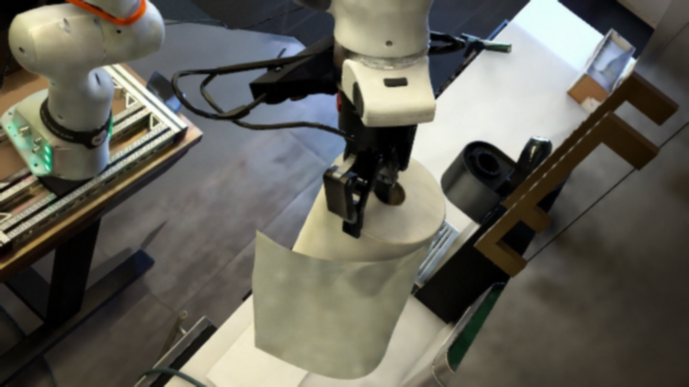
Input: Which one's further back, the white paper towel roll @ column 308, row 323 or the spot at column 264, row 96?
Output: the white paper towel roll @ column 308, row 323
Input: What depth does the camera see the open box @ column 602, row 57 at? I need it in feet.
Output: 7.4 feet
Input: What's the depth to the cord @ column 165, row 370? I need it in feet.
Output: 3.9 feet
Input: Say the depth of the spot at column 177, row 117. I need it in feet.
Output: 5.2 feet
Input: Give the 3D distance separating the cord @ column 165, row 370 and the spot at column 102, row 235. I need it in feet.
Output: 3.9 feet
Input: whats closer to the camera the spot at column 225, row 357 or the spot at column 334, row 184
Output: the spot at column 334, row 184
